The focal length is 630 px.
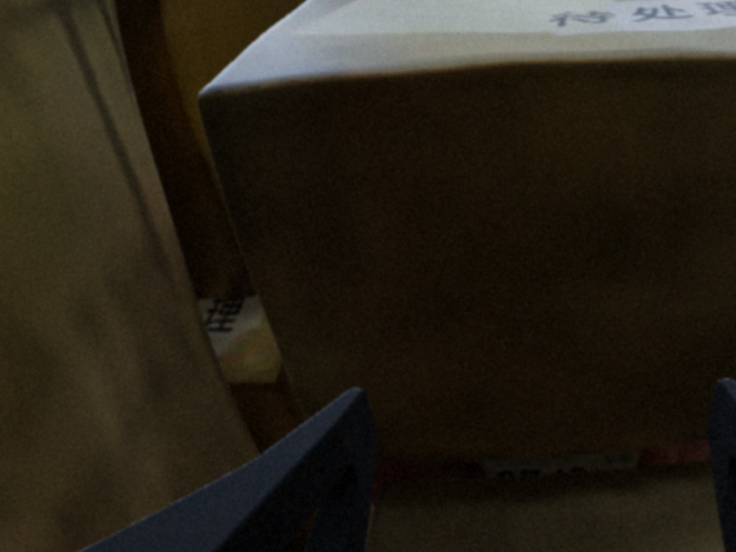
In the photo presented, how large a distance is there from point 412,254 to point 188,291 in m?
0.064

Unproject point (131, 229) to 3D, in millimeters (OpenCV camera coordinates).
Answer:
(-54, -9, 135)

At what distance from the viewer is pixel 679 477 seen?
0.173m

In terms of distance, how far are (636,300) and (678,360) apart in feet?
0.078

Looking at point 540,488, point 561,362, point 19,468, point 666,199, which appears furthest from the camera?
point 540,488

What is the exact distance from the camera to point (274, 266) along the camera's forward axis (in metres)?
0.139

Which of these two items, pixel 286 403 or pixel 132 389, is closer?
pixel 132 389

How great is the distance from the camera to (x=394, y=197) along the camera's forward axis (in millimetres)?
124

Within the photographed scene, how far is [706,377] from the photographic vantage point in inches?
5.61

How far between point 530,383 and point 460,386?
1.8cm

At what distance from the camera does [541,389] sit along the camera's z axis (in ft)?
0.492

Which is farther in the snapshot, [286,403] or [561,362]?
[286,403]

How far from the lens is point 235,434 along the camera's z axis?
0.591ft

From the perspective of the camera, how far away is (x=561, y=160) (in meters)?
0.115

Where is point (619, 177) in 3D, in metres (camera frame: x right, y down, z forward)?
(0.049, -0.019, 0.115)

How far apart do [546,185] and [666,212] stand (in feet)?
0.088

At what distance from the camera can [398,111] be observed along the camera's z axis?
113mm
